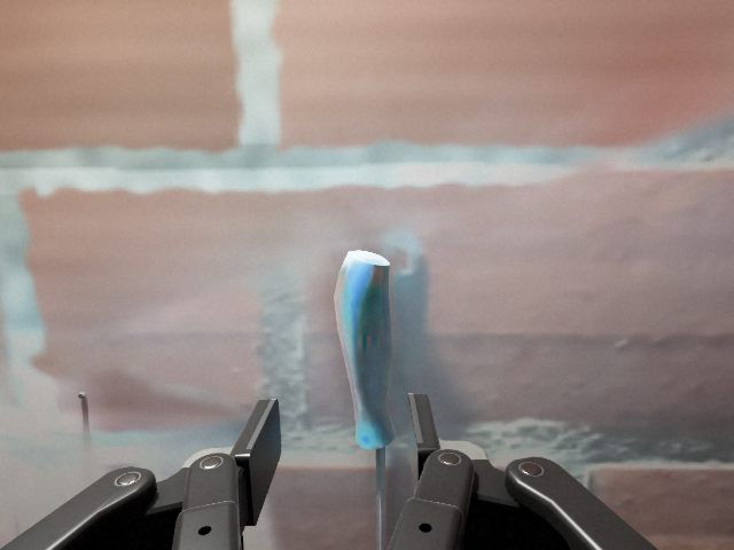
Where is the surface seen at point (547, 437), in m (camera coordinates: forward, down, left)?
(0.244, 0.087, -0.097)

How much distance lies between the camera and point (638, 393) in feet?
0.78

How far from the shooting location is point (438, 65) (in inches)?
7.98

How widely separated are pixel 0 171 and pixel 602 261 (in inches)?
11.65

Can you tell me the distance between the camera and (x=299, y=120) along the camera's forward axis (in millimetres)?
210

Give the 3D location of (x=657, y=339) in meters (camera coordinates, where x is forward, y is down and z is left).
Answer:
(0.229, 0.033, -0.146)

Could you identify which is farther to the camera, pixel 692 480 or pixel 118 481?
pixel 692 480

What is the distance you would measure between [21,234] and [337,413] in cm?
18.5

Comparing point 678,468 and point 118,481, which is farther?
point 678,468

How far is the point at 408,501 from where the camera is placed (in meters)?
0.09

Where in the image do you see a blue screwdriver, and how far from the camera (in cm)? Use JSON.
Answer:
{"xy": [365, 284], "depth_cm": 19.5}

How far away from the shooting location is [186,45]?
0.20 metres

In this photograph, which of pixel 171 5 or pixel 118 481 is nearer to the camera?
pixel 118 481

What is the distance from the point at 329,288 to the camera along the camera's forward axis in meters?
0.23

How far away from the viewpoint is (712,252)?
8.56 inches

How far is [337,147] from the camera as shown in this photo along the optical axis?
213 millimetres

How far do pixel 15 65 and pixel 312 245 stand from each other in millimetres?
159

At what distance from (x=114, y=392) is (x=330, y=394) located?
0.12 metres
